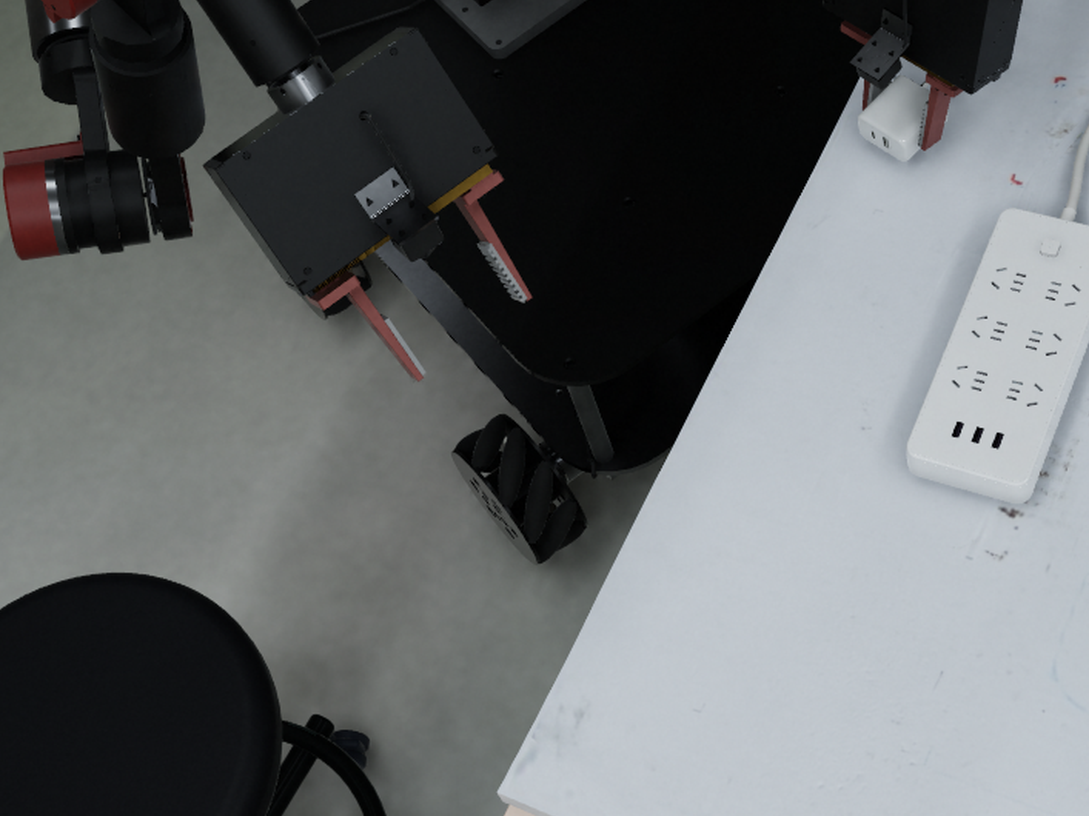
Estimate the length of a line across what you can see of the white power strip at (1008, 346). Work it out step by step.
Real size: about 8.9 cm
Edges: (953, 326), (1076, 372)
Apparent size = sqrt((1076 - 953)^2 + (372 - 326)^2) = 131 px
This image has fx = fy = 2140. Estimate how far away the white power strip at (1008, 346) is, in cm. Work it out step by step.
Distance from the camera = focal length * real size / apparent size = 2140 * 8.9 / 131 = 145.4 cm
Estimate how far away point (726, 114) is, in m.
2.060
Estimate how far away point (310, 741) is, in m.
2.049
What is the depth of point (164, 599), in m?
1.754
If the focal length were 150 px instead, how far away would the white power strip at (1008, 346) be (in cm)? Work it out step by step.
Distance from the camera = focal length * real size / apparent size = 150 * 8.9 / 131 = 10.2 cm
